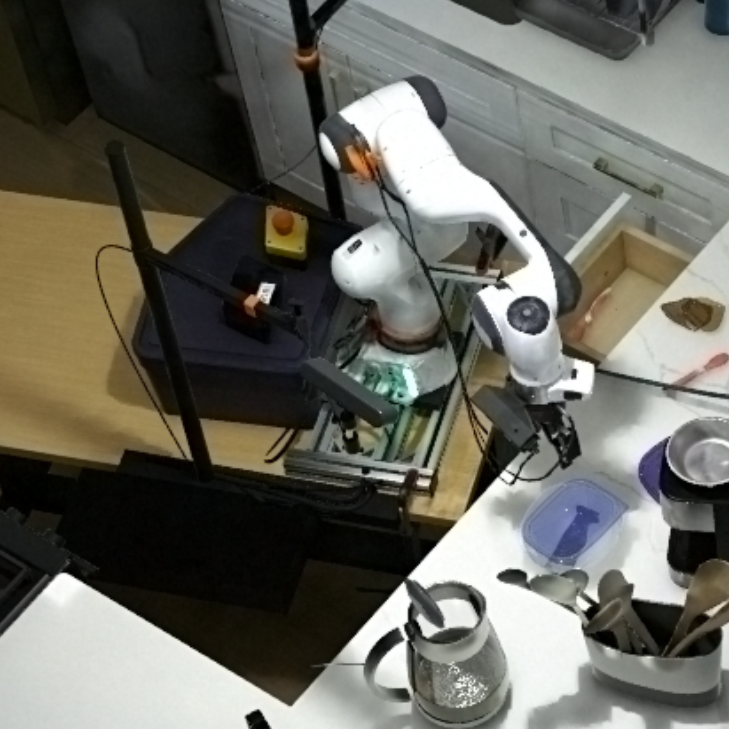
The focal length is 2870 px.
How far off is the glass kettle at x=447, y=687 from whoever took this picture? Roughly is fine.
about 4.5 m
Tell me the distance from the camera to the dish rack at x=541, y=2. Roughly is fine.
about 5.6 m
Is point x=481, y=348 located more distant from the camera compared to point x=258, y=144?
no
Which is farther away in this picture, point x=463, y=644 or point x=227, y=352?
point x=227, y=352
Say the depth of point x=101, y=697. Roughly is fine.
about 4.7 m
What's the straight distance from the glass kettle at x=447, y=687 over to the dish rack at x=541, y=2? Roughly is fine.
about 1.6 m
